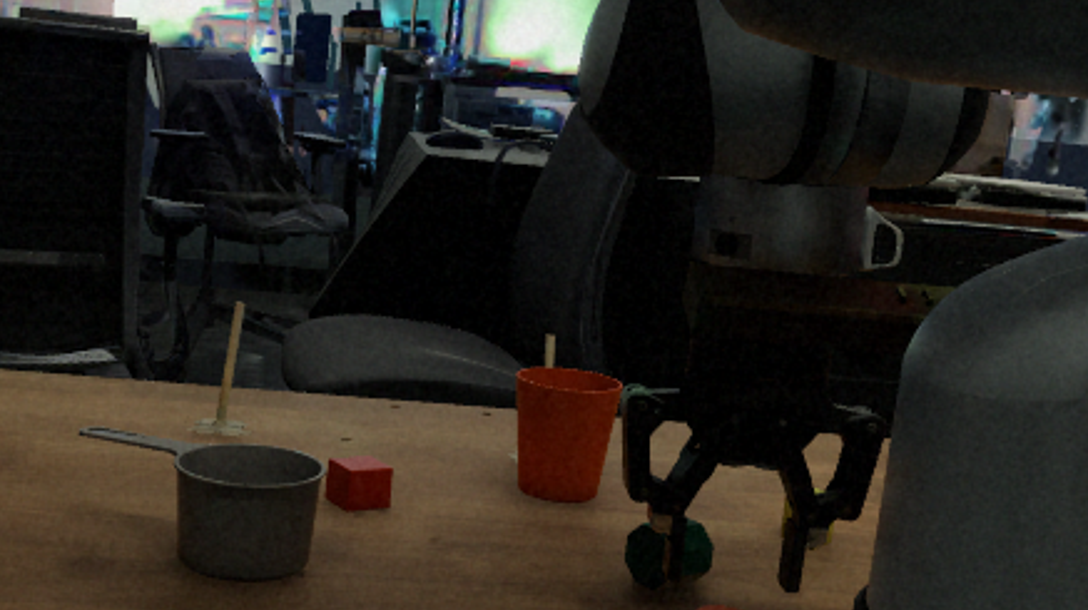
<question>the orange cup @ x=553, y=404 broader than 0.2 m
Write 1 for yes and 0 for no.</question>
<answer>0</answer>
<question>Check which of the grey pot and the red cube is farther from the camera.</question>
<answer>The red cube.</answer>
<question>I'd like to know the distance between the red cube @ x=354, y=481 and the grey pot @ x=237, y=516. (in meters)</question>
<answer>0.165 m.</answer>
